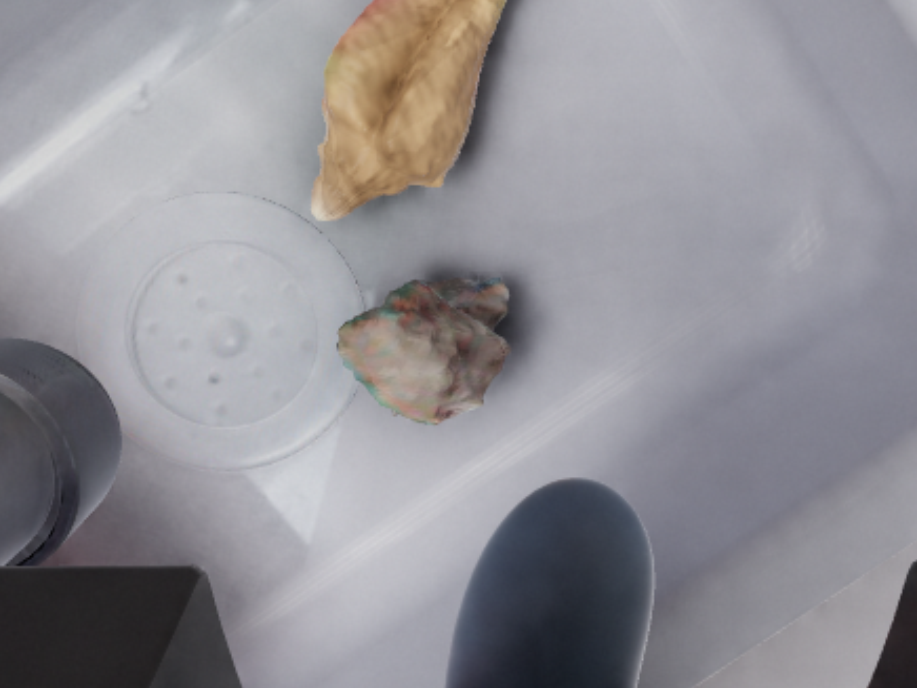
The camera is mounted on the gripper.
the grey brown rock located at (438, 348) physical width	3.4 cm
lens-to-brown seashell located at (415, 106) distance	20.4 cm
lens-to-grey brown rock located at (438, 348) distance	21.2 cm
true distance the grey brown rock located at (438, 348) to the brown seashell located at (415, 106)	4.7 cm
